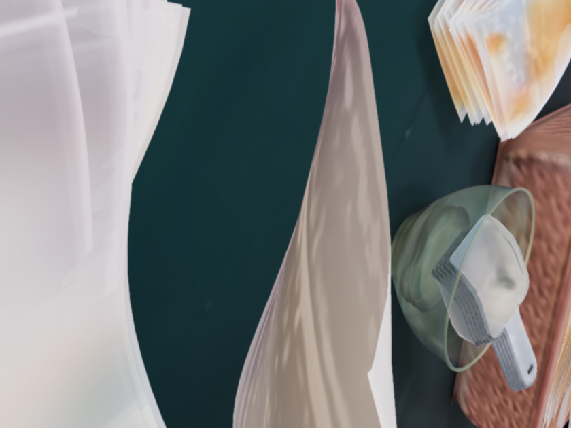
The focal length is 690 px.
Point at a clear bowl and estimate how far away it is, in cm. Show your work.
Location: (421, 284)
Opposite edges: (419, 340), (490, 184)
Span in the image = √((490 - 419)² + (340 - 184)²) = 171 px
True span ≈ 10.5 cm
Depth = focal length × true span / span in the image = 690 × 10.5 / 171 = 42.4 cm
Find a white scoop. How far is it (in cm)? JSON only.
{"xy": [489, 282], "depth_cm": 47.3}
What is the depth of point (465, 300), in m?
0.44
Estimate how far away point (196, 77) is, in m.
0.28
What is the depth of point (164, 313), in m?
0.30
